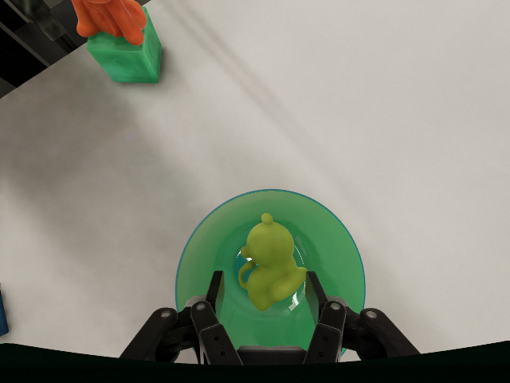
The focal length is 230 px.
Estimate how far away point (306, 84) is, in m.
0.305
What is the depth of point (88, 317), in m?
0.246
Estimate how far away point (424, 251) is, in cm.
28.1
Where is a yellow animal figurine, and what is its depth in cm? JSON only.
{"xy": [268, 282], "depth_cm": 23.4}
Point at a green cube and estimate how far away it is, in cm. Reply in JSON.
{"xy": [113, 57], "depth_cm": 24.6}
